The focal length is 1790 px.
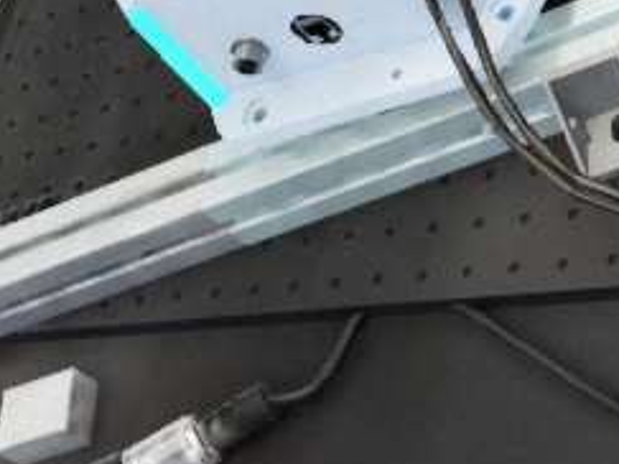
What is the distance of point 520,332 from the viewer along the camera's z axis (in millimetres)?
793

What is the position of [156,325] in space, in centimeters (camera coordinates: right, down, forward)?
(-7.7, 4.7, 92.9)

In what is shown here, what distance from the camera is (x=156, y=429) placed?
905mm

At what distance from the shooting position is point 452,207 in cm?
83.8

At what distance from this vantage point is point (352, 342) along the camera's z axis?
2.786ft

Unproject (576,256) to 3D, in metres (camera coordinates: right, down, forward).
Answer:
(0.117, 0.011, 0.778)

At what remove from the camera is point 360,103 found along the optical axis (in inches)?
31.68

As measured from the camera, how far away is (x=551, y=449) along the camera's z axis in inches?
29.59

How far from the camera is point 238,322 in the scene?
0.90m

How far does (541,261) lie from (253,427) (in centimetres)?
16.3

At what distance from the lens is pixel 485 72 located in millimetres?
739
